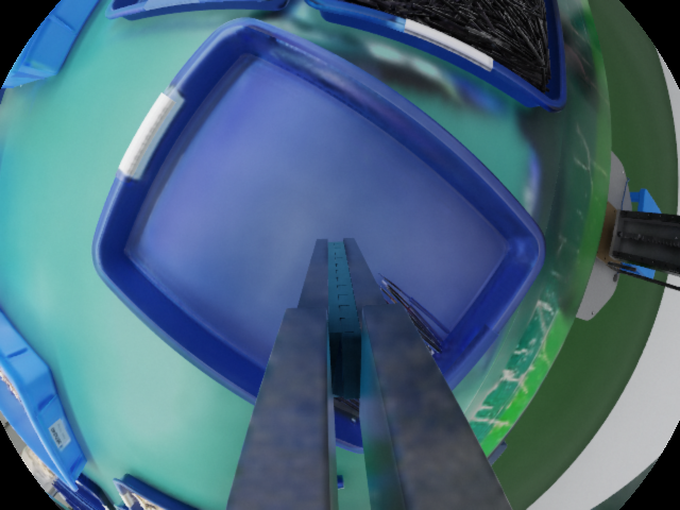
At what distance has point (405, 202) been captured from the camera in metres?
0.128

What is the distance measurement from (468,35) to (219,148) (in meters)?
0.151

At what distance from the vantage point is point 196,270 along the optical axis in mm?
130

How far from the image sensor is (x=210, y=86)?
0.112 meters

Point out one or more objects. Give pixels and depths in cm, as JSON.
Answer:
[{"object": "blue tray", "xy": [217, 202], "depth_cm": 12.5}, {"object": "thin black sleeved wires", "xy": [424, 327], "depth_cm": 13.6}]

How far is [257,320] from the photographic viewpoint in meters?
0.135

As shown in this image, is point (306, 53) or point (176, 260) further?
point (176, 260)

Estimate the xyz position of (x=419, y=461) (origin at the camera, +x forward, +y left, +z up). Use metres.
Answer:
(0.014, -0.006, -0.015)

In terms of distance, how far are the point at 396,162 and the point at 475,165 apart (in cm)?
4.0

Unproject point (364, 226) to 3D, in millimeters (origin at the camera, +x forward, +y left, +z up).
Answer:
(129, -12, 14)

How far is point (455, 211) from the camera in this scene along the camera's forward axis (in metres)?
0.129

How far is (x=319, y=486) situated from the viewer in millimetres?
13

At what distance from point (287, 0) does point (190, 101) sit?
0.284 feet

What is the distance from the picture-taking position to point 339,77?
100mm

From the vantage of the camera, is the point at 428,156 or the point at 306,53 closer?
the point at 306,53

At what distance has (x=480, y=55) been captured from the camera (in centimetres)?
9.2
